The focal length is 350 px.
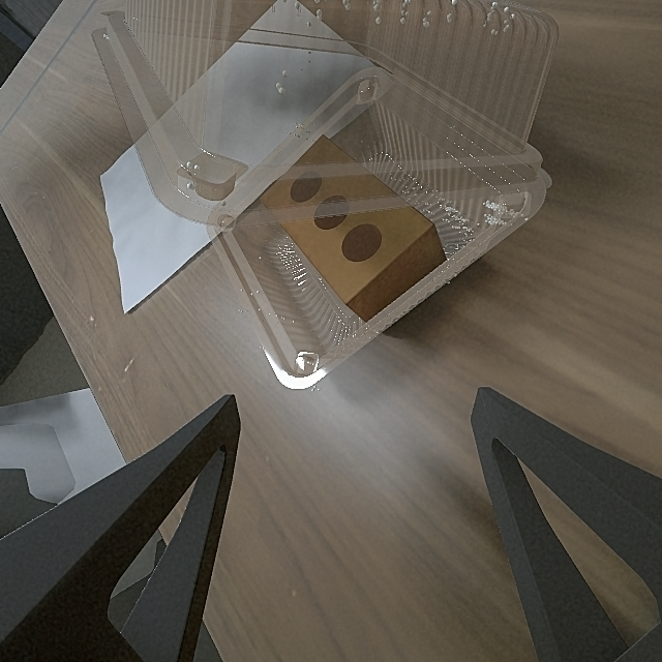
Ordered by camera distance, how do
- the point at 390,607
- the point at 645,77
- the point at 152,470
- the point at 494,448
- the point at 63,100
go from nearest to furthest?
the point at 152,470
the point at 494,448
the point at 390,607
the point at 645,77
the point at 63,100

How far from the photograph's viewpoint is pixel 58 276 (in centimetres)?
38.6

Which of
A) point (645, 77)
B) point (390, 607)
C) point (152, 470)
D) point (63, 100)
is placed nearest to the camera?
point (152, 470)

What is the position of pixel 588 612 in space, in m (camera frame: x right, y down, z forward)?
(0.054, 0.060, 0.074)

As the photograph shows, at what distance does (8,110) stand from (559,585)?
104.5 cm

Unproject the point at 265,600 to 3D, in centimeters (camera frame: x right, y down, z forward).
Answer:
(-3.3, 13.7, 17.8)

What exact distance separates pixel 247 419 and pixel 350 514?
0.083 m

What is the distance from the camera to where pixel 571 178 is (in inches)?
6.88

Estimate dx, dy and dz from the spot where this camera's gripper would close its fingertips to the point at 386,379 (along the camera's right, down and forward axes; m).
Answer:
(0.022, 0.002, 0.077)

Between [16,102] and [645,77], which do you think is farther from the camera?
[16,102]

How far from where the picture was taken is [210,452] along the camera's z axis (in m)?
0.088

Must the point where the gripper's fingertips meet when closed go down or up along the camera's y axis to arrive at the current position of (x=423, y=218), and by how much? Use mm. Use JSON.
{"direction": "up", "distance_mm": 74}

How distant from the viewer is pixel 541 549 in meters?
0.081

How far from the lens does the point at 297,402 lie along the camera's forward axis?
20.5 centimetres

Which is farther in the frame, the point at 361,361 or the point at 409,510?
the point at 361,361

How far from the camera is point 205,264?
0.281 m

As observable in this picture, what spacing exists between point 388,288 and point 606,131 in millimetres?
134

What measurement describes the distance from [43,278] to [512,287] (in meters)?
0.475

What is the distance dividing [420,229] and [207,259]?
187 millimetres

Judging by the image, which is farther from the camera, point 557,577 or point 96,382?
point 96,382

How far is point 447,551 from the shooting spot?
15.0 cm

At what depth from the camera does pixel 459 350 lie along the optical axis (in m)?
0.174

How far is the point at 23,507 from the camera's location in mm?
435

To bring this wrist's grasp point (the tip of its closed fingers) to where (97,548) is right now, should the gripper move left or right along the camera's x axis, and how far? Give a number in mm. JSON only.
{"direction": "left", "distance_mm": 40}

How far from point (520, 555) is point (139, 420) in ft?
0.844

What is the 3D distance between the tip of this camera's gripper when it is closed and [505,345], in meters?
0.095

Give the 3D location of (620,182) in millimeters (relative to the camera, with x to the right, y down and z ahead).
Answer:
(135, -69, 164)
